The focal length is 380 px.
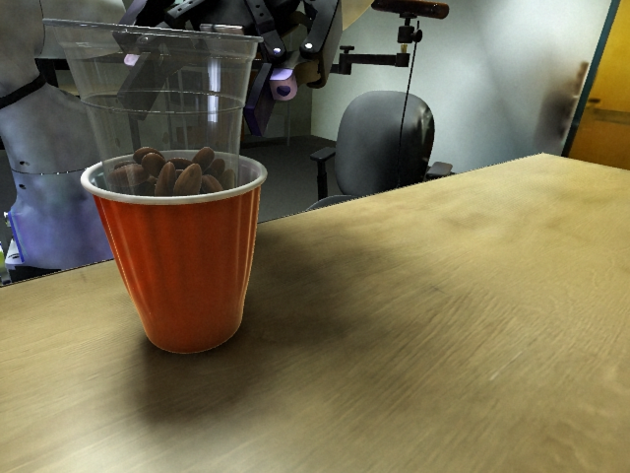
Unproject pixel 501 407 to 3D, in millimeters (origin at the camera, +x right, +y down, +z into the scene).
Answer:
(105, 97, 215)

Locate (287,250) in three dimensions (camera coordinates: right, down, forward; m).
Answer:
(-0.027, 0.014, 0.373)

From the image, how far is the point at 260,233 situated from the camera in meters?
0.41

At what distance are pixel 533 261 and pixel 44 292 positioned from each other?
0.43m

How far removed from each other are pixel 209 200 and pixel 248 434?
11.8 centimetres

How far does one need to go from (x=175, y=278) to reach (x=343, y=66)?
3.334ft

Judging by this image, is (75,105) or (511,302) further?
(75,105)

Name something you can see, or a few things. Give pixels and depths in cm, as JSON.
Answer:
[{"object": "transparent cup", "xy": [175, 102], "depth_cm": 16.7}, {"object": "orange cup", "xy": [201, 258], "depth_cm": 20.1}]

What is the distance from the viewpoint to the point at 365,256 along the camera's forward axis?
370 millimetres

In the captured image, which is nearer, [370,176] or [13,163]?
[13,163]

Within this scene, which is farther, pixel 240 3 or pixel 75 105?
pixel 75 105

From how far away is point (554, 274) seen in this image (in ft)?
1.18

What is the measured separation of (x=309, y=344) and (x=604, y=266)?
1.052ft

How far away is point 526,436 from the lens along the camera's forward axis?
0.20 meters

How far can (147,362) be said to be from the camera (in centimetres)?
23.1

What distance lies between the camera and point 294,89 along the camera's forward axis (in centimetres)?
22.9

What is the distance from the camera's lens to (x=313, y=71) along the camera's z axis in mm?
229

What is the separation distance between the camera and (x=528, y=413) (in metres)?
0.21
